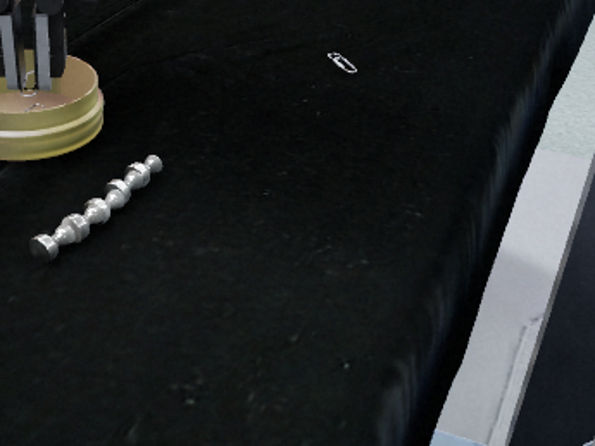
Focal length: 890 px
[INFO] the knobbly rod at x=38, y=247 z-depth: 32.8cm.
[INFO] distance from camera to the point at x=247, y=245: 35.3cm.
[INFO] nearest pick (the point at x=347, y=185, the point at x=185, y=73): The point at x=347, y=185.
[INFO] closest between the point at x=219, y=66 and the point at x=18, y=221: The point at x=18, y=221.
[INFO] the knobbly rod at x=38, y=247 to the point at x=347, y=185 dist: 14.2cm.
[INFO] distance from camera to the point at x=445, y=350: 36.9cm.
